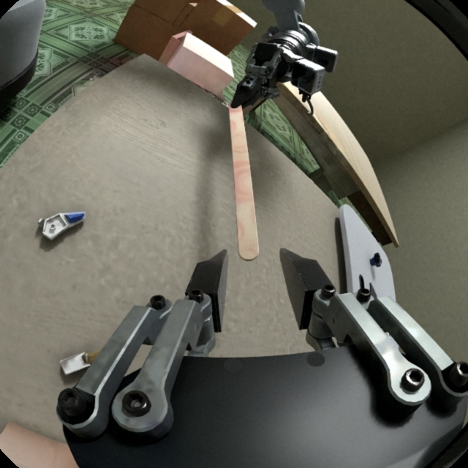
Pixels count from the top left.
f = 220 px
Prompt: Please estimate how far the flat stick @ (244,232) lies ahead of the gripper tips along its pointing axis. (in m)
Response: Only counting the approach direction, the flat stick @ (244,232) is forward of the fingertip plane by 0.021 metres.

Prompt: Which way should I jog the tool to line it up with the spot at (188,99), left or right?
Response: To center on the spot at (188,99), the arm must translate left.

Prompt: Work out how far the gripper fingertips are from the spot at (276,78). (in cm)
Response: The spot at (276,78) sits 27.5 centimetres from the gripper's fingertips.

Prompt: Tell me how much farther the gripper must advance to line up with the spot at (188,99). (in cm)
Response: Projected onto the approach axis, the distance from the fingertips to the spot at (188,99) comes to 15.4 centimetres.

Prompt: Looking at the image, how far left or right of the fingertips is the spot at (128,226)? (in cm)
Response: With respect to the gripper tips, the lateral displacement of the spot at (128,226) is 9.0 centimetres to the left.

